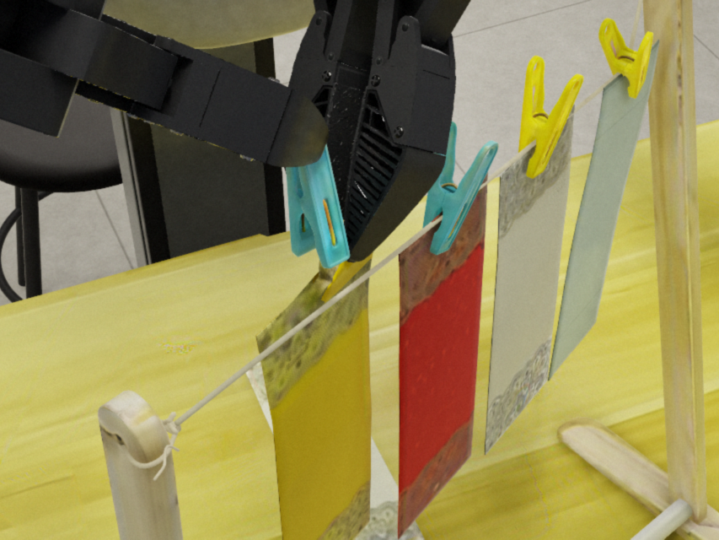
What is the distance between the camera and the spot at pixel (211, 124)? 443 millimeters from the camera.
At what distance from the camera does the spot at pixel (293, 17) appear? 952 millimeters, roughly.
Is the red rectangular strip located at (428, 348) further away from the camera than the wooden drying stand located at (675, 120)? No
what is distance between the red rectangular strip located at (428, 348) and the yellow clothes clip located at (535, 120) approx 120 millimeters
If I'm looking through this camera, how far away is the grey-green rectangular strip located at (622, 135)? Roughly 754 millimeters.
